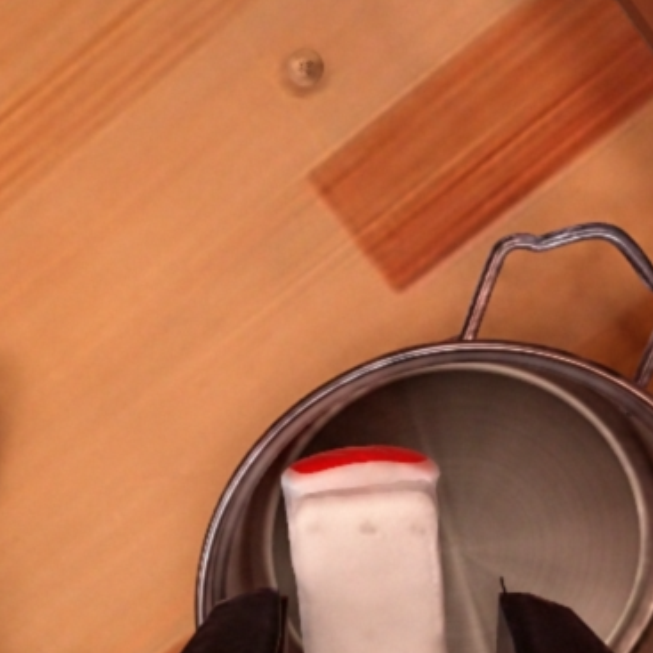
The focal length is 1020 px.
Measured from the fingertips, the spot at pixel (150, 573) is 2.4 inches away.
